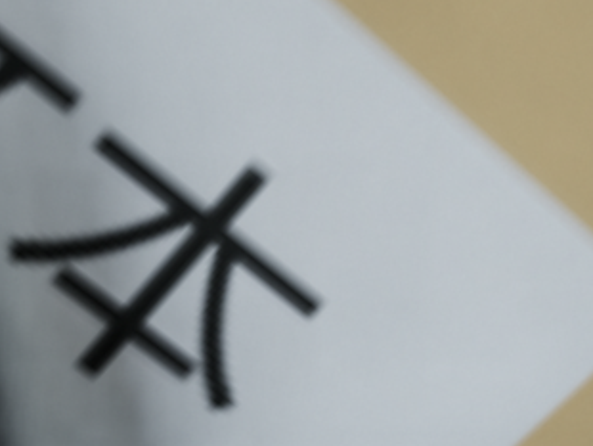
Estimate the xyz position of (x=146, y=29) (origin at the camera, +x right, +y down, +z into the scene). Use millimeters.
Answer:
(-12, -15, 91)

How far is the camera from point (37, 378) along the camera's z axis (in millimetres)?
100

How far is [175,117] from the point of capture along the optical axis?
0.093m

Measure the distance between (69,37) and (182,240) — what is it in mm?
19

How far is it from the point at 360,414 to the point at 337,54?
33mm

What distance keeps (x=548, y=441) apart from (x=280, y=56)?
43 millimetres

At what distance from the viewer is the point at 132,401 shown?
101 mm

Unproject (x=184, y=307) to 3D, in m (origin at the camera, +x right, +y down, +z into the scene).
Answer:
(-0.010, 0.008, 0.098)

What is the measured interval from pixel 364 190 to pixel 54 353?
3.2cm

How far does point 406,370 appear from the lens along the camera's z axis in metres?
0.100

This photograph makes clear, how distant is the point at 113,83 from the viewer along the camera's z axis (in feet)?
0.302

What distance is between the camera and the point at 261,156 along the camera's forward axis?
0.094 metres

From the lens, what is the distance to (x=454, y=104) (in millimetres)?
93

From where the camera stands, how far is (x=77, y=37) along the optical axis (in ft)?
0.298

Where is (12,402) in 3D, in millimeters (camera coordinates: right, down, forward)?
(-26, 17, 101)

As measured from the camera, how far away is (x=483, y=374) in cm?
10.0

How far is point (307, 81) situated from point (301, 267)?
16 mm
